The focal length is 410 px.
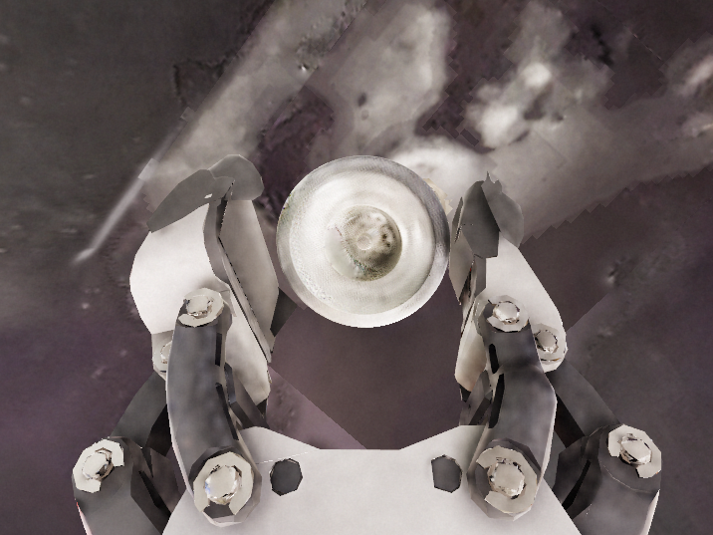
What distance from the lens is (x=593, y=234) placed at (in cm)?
20.5

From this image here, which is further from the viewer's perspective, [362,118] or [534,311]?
[362,118]

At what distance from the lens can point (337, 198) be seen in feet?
0.435

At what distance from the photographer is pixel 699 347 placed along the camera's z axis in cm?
19.3

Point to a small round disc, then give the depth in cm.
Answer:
(344,264), 14.4 cm

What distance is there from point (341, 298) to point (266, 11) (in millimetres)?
145

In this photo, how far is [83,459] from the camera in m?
0.075

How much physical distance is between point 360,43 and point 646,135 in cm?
14.1

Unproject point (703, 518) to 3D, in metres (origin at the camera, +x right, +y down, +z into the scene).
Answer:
(0.134, 0.097, 0.162)

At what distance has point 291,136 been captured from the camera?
209 mm

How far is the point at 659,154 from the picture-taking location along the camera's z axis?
195 mm

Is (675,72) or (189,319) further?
(675,72)

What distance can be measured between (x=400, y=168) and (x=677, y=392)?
0.172m

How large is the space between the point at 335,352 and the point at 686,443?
6.42 inches

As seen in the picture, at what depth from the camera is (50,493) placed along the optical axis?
0.181m

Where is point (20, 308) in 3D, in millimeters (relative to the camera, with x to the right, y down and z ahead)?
(-169, 21, 205)

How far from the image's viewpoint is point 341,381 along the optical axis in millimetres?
231

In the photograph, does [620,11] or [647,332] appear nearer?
[620,11]
